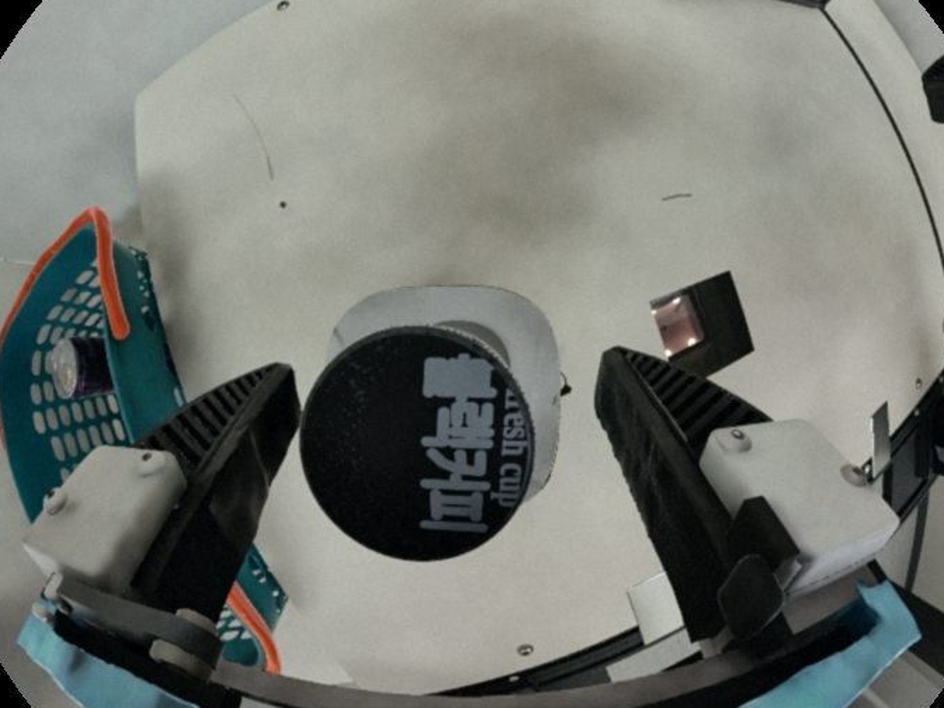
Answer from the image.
**gripper to the point at 301,138 move?? left right up down fwd back
[A] left: 108 millimeters, then down: 99 millimeters, then forward: 153 millimeters
[B] right: 108 millimeters, then down: 99 millimeters, then forward: 153 millimeters
[C] right: 108 millimeters, then up: 99 millimeters, then forward: 153 millimeters
[D] left: 108 millimeters, then up: 99 millimeters, then forward: 153 millimeters**
[D]

**gripper to the point at 517,87 move?? left right up down fwd back
[A] right: 38 millimeters, then down: 127 millimeters, then forward: 164 millimeters
[B] left: 38 millimeters, then down: 127 millimeters, then forward: 164 millimeters
[C] left: 38 millimeters, then up: 127 millimeters, then forward: 164 millimeters
[D] right: 38 millimeters, then up: 127 millimeters, then forward: 164 millimeters**
[D]

**gripper to the point at 474,52 move?? left right up down fwd back
[A] right: 9 millimeters, then up: 157 millimeters, then forward: 178 millimeters
[B] right: 9 millimeters, then down: 157 millimeters, then forward: 178 millimeters**
[A]

**Left or right of the claw is the teal basket at 135,370?
[A] right
[B] left**
[B]

**What's the z-distance of the teal basket at 135,370 from the camera?
[A] 269 millimeters
[B] 612 millimeters
[C] 178 millimeters
[D] 405 millimeters**
[C]

